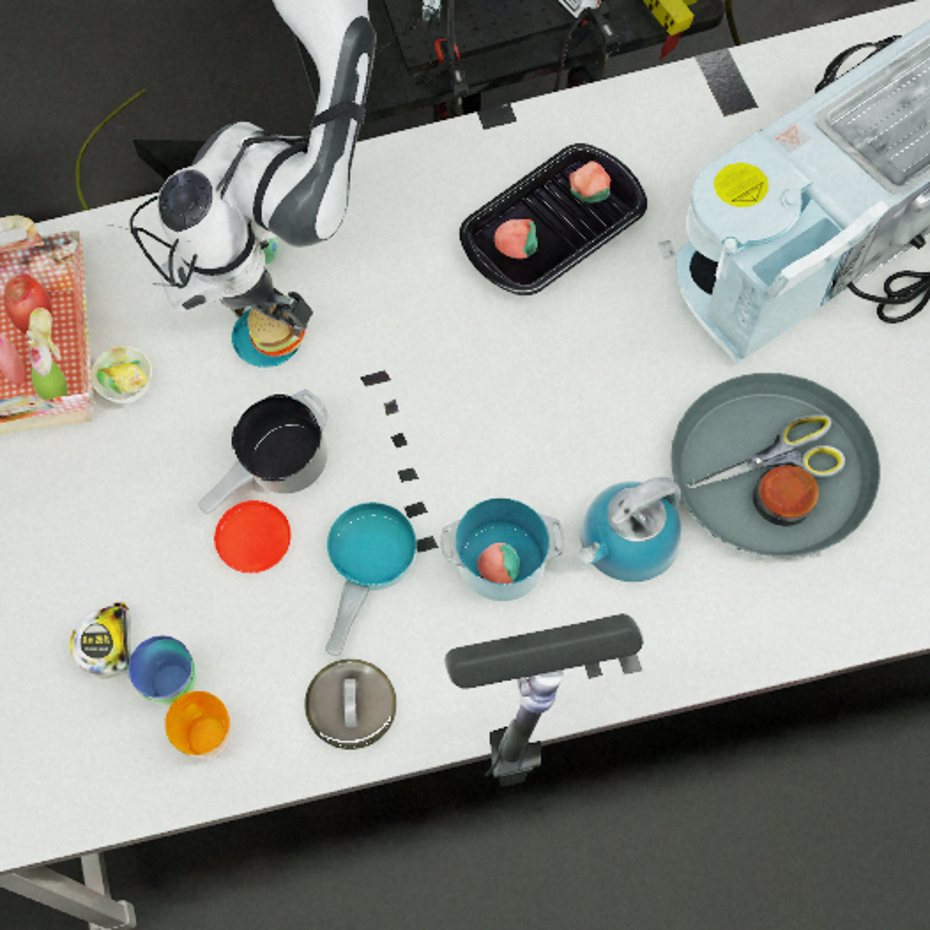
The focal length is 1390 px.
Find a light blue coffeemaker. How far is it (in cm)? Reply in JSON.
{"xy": [780, 257], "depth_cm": 168.4}
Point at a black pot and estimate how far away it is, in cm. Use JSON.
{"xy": [273, 423], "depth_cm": 184.7}
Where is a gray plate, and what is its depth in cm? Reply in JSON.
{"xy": [725, 414], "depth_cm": 179.1}
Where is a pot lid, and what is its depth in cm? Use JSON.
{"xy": [340, 720], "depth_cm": 169.3}
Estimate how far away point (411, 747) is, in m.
1.681
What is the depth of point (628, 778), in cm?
238.6
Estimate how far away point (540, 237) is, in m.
1.922
